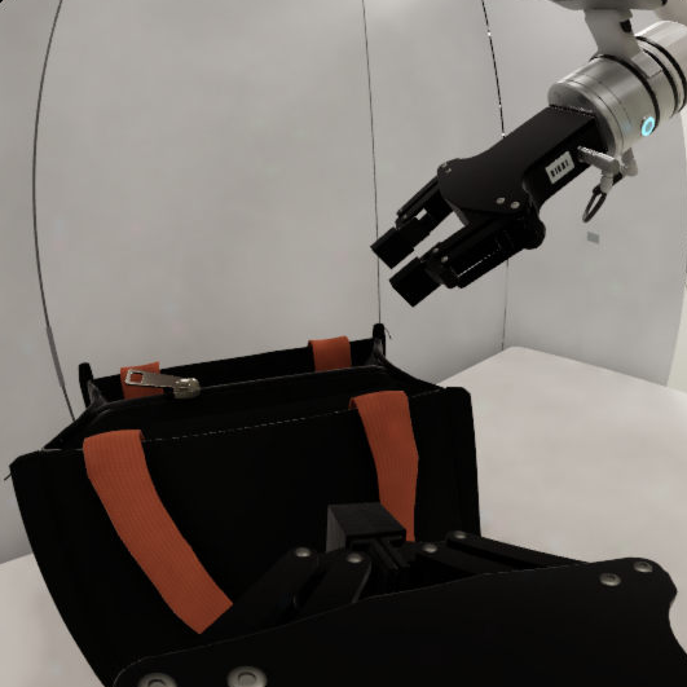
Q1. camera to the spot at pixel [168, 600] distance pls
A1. 0.107 m

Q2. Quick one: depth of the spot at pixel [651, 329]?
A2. 0.501 m

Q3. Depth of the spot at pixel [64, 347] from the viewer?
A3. 0.241 m

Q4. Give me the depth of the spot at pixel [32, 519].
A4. 0.092 m

